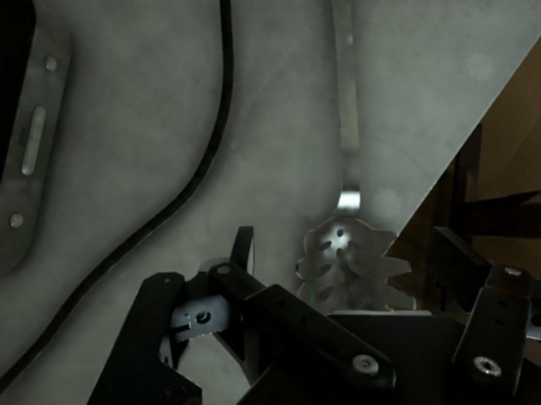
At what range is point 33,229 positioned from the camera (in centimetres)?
19.2

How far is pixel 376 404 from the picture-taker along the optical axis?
64 millimetres

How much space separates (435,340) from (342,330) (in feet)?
0.090

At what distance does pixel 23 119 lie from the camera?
173 mm

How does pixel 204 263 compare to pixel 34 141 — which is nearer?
pixel 204 263

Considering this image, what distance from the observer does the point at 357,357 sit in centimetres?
6.9

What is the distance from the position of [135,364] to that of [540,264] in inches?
55.92

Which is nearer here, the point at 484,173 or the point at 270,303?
the point at 270,303

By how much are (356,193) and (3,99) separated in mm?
192

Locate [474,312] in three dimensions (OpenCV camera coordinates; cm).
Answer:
(5.4, 2.9, 8.4)

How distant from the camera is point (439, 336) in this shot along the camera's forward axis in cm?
8.6

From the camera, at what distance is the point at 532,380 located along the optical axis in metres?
0.073

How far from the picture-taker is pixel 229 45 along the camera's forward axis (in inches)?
7.20

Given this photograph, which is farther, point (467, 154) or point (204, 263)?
point (467, 154)

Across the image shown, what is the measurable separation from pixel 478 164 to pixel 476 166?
0.035ft

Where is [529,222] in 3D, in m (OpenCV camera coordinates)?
(0.604, 0.046, 0.743)

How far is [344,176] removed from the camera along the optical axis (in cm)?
17.0
